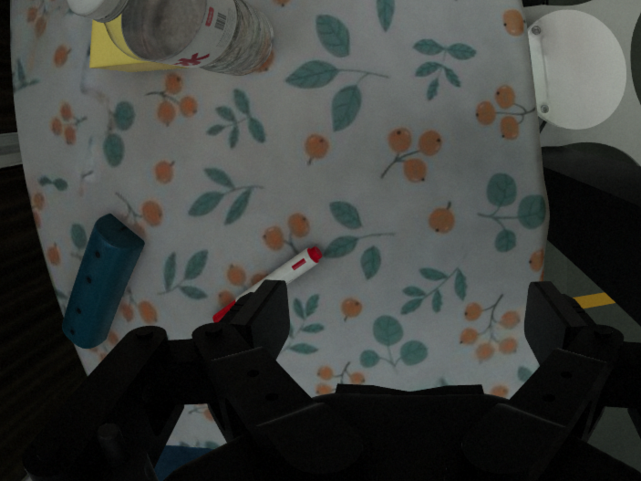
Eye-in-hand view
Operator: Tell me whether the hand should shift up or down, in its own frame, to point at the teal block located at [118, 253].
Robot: For pointing at the teal block located at [118, 253], the required vertical shift in the gripper frame is down.
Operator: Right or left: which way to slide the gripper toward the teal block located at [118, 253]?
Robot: With respect to the fingers, the teal block located at [118, 253] is located on the left.
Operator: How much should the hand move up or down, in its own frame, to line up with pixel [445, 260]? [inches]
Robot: The up/down move of the end effector in its own frame that lines it up with pixel [445, 260] is 2.7 in down.
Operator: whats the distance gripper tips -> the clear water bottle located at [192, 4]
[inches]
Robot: The Euclidean distance from the gripper fingertips to the clear water bottle located at [192, 4] is 7.5 in.
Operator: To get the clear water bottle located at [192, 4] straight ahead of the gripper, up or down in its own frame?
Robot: In the gripper's own frame, pointing straight at the clear water bottle located at [192, 4] requires the gripper to move up.
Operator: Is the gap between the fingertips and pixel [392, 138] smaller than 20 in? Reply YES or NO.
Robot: YES
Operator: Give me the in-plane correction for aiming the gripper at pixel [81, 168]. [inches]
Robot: To point right at pixel [81, 168], I need to shift 14.1 in to the left and 0.9 in up.
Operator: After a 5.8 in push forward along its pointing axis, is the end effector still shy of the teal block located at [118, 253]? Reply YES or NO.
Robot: YES
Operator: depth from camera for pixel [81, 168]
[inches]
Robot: The camera is separated from pixel [81, 168] by 15.4 in.
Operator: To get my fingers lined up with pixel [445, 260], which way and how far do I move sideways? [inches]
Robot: The left/right displacement of pixel [445, 260] relative to the tool tip is 1.5 in to the right.
